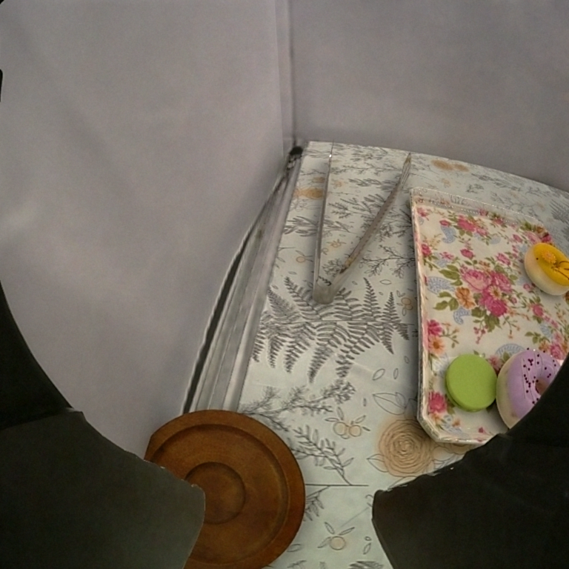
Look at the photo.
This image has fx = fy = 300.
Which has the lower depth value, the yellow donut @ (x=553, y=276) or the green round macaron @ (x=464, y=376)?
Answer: It looks like the green round macaron is nearer.
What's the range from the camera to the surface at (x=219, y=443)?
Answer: 16.3 centimeters, roughly.
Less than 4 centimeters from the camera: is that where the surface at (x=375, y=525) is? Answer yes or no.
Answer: no
